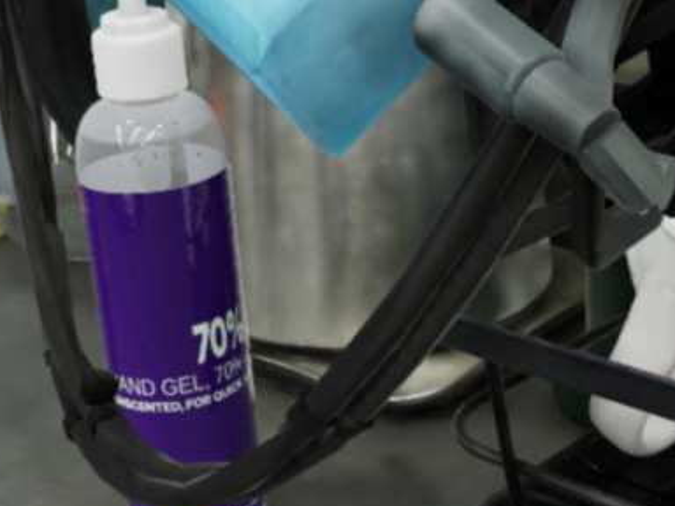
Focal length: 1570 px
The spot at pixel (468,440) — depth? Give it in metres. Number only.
0.420
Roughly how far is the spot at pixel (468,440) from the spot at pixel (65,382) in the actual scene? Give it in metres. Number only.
0.187
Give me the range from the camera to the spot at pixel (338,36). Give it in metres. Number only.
0.149
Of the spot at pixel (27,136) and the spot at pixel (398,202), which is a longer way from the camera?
spot at pixel (398,202)
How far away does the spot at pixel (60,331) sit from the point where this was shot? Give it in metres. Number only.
0.263
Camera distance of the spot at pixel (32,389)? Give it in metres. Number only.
0.659
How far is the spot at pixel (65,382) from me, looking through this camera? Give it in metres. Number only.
0.254
